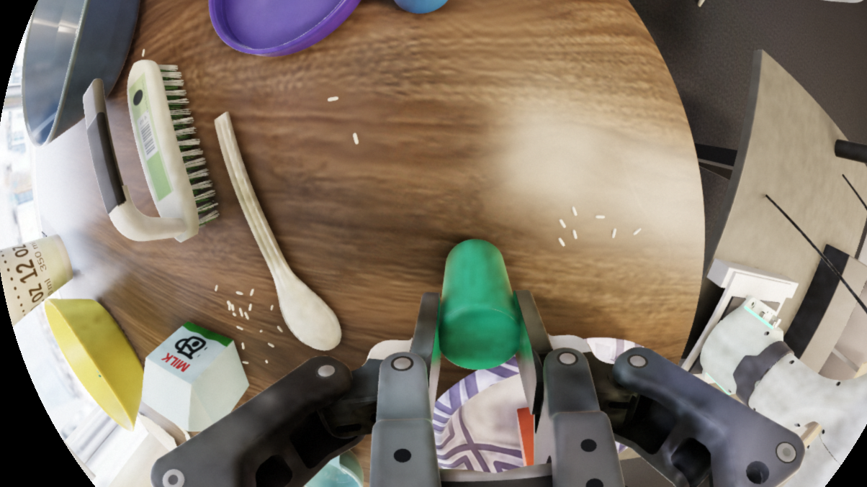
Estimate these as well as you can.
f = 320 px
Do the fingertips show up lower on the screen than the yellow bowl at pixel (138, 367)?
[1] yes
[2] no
[2] no
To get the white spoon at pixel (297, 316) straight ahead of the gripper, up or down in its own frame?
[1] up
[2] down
[2] down
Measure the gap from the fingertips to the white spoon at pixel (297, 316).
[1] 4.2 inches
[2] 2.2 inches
[1] 4.2 inches
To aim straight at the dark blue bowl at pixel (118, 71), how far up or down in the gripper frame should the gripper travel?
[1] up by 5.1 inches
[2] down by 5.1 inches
[1] up by 5.1 inches
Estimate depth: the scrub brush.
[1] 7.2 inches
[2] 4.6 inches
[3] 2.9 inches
[2] 4.6 inches
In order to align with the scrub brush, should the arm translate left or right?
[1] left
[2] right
[1] left
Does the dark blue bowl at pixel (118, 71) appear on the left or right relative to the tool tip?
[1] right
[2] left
[2] left
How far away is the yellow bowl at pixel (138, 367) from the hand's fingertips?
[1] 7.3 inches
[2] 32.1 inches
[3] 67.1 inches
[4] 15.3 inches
[4] 15.3 inches
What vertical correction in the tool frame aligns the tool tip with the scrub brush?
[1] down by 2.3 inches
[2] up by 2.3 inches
[2] up by 2.3 inches
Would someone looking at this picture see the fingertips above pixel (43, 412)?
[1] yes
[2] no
[1] yes
